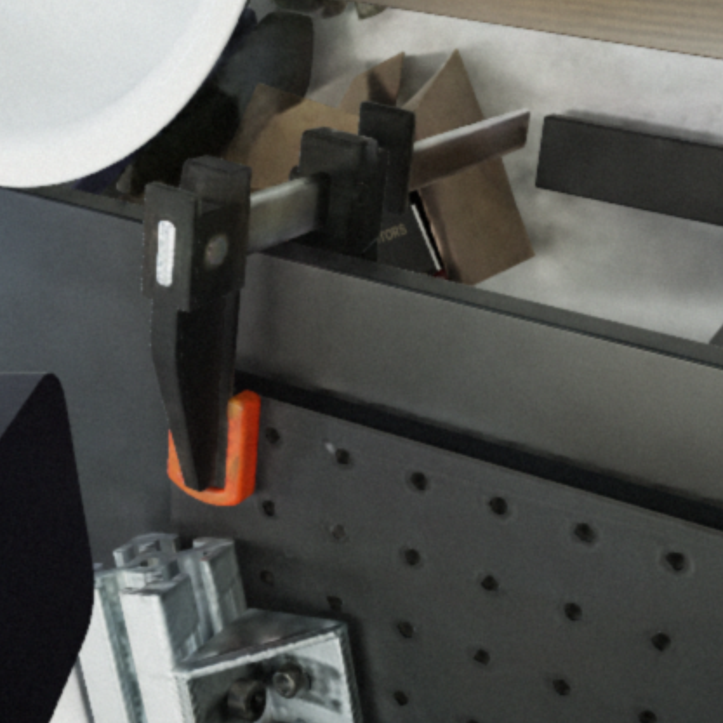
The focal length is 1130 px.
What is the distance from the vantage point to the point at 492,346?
1.036ft

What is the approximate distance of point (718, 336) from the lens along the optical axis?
536 mm

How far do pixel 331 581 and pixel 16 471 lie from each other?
11.40 inches

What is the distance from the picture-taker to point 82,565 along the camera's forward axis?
86 millimetres

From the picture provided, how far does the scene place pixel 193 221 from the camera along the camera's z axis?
29.9 cm

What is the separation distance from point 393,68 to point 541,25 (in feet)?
2.577

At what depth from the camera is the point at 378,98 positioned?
1.042 meters

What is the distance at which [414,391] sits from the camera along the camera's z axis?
334 mm

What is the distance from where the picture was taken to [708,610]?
0.959ft

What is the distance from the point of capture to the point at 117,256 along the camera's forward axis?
1.237 feet

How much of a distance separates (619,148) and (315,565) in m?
0.718

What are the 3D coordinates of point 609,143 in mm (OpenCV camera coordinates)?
(220, -194, 988)

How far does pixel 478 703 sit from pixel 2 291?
0.217 metres

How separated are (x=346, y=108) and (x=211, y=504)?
2.440ft

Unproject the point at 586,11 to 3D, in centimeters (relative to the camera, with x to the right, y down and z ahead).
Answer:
(6.2, -9.6, 30.5)

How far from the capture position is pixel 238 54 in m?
1.053

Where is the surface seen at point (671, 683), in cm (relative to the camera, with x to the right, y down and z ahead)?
(8.4, 8.8, 30.4)

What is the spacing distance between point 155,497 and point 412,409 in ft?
0.374
